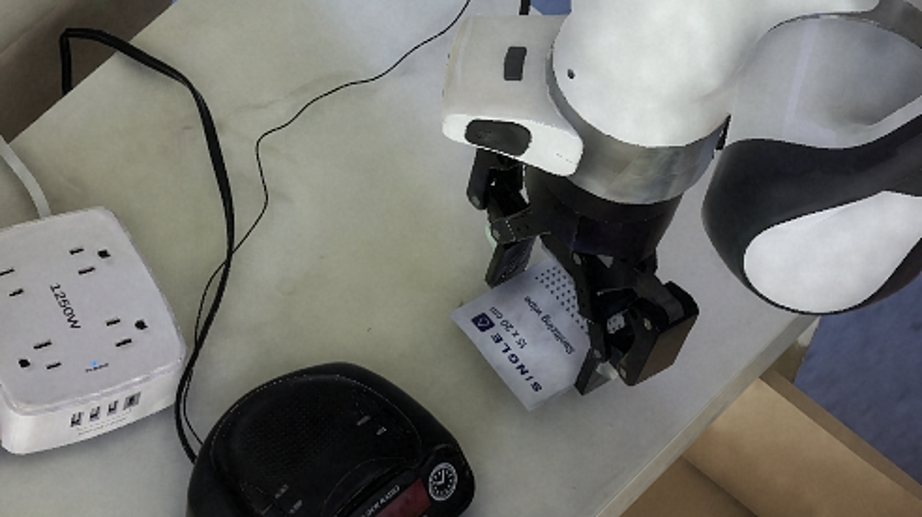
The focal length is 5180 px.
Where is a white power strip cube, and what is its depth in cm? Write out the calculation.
Pixel: (38, 338)
Edge pixels: (19, 224), (102, 432)
Apparent size = sqrt((102 - 19)**2 + (432 - 224)**2) = 224 px
Real size ~ 11.3 cm
Depth = focal length * real size / apparent size = 5180 * 11.3 / 224 = 261.3 cm
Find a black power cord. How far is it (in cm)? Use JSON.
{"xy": [66, 55], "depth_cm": 274.6}
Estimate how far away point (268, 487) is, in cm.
251.0
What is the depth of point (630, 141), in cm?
240.8
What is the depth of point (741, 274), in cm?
232.7
